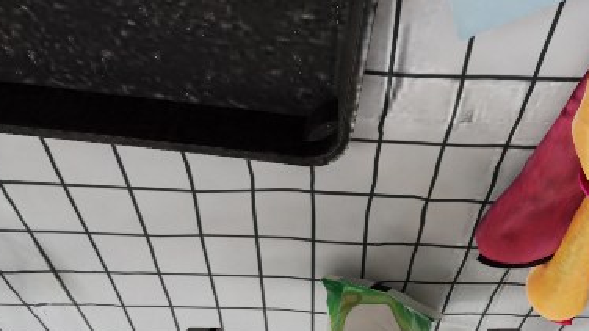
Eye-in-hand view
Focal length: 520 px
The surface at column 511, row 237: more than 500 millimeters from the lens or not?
no
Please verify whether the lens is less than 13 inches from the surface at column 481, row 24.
yes
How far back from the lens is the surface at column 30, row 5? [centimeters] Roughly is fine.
About 25 centimeters.
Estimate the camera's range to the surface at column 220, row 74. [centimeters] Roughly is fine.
It's 27 centimeters away.
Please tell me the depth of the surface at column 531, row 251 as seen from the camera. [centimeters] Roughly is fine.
Depth: 31 centimeters.
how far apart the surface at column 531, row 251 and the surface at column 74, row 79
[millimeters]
Estimated: 279 millimeters.
